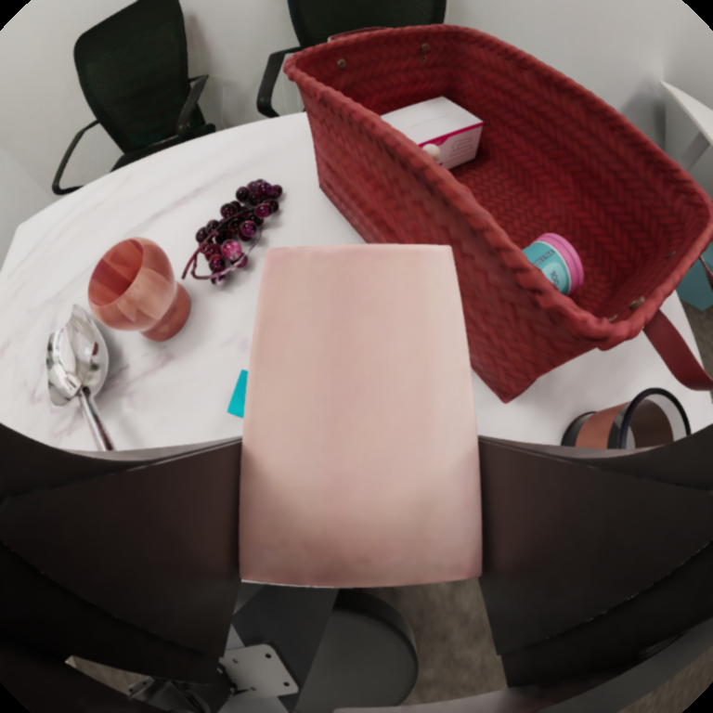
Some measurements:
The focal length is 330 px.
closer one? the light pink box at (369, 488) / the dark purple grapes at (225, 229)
The closer one is the light pink box.
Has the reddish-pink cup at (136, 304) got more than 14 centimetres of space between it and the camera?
Yes.
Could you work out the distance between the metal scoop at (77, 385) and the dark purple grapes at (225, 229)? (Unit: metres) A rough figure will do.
About 0.27 metres.
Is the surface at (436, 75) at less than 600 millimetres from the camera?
Yes.
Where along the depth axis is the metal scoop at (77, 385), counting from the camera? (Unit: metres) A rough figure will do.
Around 0.31 metres.
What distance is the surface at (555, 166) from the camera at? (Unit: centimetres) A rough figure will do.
The surface at (555, 166) sits about 30 centimetres away.
